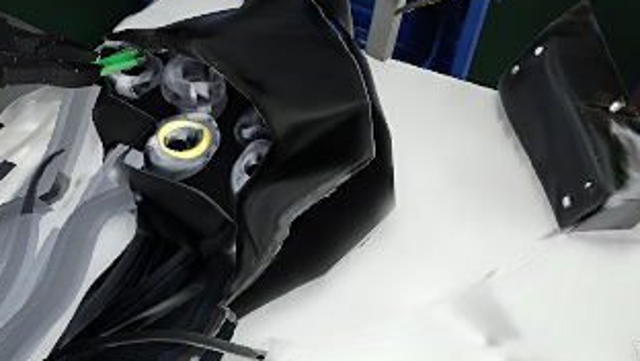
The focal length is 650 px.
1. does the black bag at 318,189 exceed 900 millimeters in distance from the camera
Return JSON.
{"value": false}
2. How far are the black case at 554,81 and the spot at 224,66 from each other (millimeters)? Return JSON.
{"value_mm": 443}
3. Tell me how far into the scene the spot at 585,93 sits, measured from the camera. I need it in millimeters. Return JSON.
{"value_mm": 852}
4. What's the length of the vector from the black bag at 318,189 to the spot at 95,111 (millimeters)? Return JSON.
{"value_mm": 373}
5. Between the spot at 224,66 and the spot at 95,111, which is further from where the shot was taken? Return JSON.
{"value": "spot at 95,111"}
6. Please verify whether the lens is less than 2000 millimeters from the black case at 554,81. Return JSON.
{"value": true}
